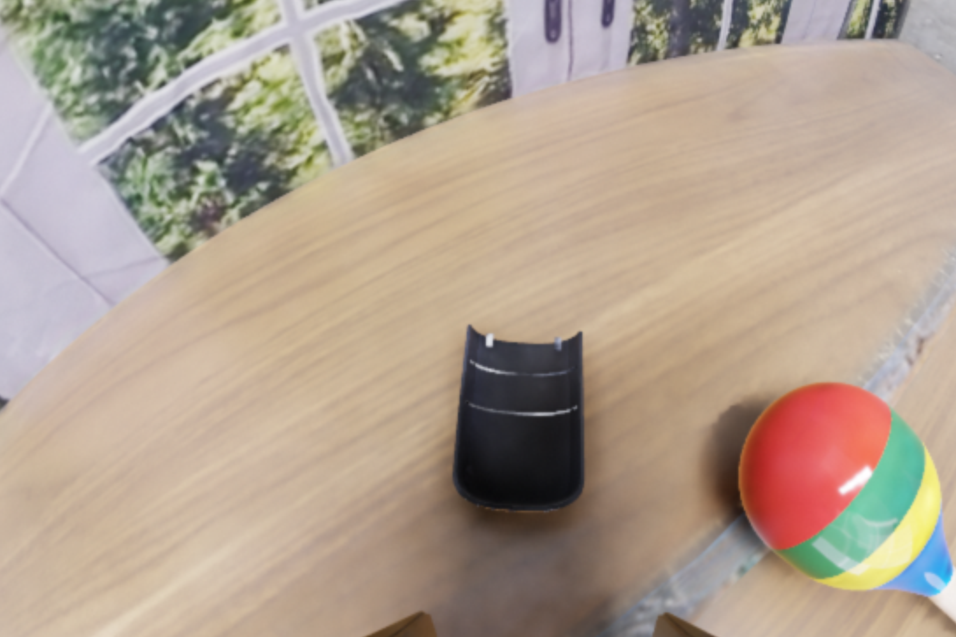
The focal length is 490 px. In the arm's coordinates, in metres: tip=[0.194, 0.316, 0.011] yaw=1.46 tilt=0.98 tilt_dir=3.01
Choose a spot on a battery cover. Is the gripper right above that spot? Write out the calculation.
Battery cover: pixel (502, 423)
Going straight down, the gripper lands at: (542, 628)
Error right in the picture ≈ -0.015 m
Error up in the picture ≈ 0.068 m
Picture right, in the arm's axes = (cos(yaw), sin(yaw)) = (cos(1.46), sin(1.46)) = (0.111, 0.994)
Picture up, in the arm's axes = (-sin(yaw), cos(yaw)) = (-0.994, 0.111)
Move = error right * picture right + error up * picture up = -0.015 * (0.111, 0.994) + 0.068 * (-0.994, 0.111) = (-0.069, -0.007) m
Target = tip + move = (0.194, 0.316) + (-0.069, -0.007) = (0.125, 0.309) m
Distance to move = sqrt((-0.069)^2 + (-0.007)^2) = 0.069 m
Lined up (within 0.02 m)? 0.069 >= 0.02, so no
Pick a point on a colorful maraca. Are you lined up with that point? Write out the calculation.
Colorful maraca: pixel (874, 522)
Going straight down, the gripper lands at: (542, 628)
Error right in the picture ≈ 0.084 m
Error up in the picture ≈ 0.017 m
Picture right, in the arm's axes = (cos(yaw), sin(yaw)) = (cos(1.46), sin(1.46)) = (0.111, 0.994)
Picture up, in the arm's axes = (-sin(yaw), cos(yaw)) = (-0.994, 0.111)
Move = error right * picture right + error up * picture up = 0.084 * (0.111, 0.994) + 0.017 * (-0.994, 0.111) = (-0.008, 0.085) m
Target = tip + move = (0.194, 0.316) + (-0.008, 0.085) = (0.186, 0.401) m
Distance to move = sqrt((-0.008)^2 + 0.085^2) = 0.085 m
Lined up (within 0.02 m)? 0.085 >= 0.02, so no
